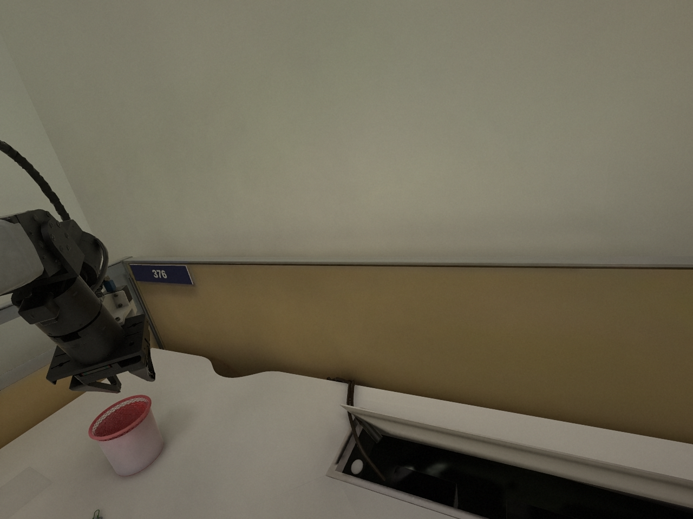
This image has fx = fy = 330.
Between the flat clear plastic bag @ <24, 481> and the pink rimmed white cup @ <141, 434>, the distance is 25.1 cm.
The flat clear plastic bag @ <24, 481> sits 58.0 cm from the camera.
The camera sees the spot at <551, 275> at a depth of 45.9 cm.
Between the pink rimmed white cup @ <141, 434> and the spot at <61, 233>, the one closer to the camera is the spot at <61, 233>.
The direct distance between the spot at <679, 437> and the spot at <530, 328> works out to 25.3 cm.
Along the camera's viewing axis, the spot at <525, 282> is 47.7 cm out.
